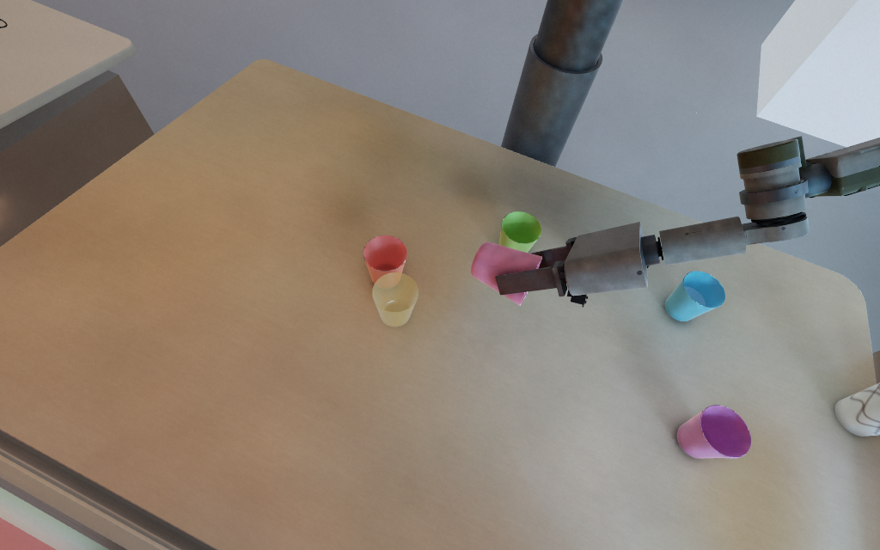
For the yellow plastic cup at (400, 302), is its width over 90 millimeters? No.
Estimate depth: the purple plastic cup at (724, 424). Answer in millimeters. 666 millimeters.
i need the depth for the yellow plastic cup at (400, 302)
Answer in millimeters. 774 millimeters.
